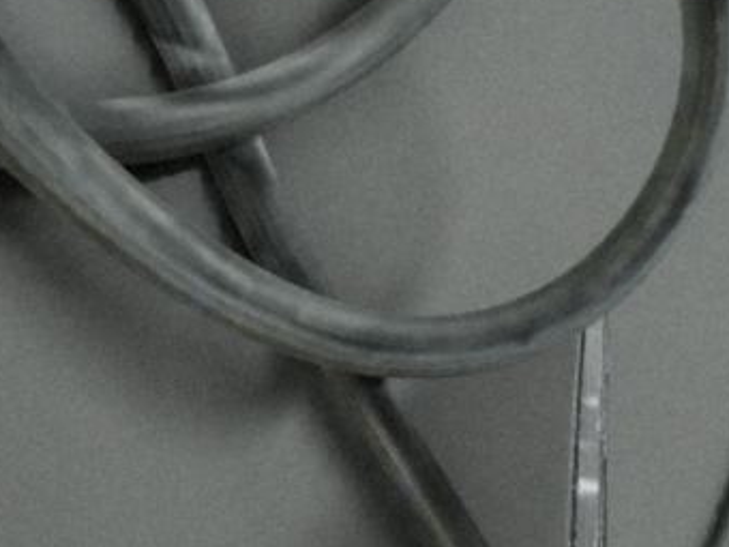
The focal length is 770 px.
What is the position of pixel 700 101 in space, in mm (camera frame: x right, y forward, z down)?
(46, 99, -24)

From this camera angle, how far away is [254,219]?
0.12 metres

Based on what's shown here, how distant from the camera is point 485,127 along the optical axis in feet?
0.56

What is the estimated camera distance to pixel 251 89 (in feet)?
0.36

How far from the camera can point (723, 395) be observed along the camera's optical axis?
274 millimetres

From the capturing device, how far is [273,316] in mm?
100

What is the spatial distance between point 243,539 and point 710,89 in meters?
0.10

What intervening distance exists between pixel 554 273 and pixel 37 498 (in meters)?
0.12

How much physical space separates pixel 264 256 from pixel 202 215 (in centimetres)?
1.1

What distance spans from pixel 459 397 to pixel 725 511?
16.8 centimetres

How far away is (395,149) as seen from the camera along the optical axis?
153 mm

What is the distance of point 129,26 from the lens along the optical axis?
0.12 meters

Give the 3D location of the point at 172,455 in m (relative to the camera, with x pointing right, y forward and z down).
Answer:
(-0.028, 0.130, 0.028)

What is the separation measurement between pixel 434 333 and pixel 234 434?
0.159ft

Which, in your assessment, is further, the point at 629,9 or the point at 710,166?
the point at 629,9

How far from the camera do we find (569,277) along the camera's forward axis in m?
0.11

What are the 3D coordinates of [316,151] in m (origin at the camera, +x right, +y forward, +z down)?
(-0.008, 0.141, -0.022)

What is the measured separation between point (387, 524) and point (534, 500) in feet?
0.17

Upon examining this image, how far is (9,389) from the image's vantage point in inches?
4.49
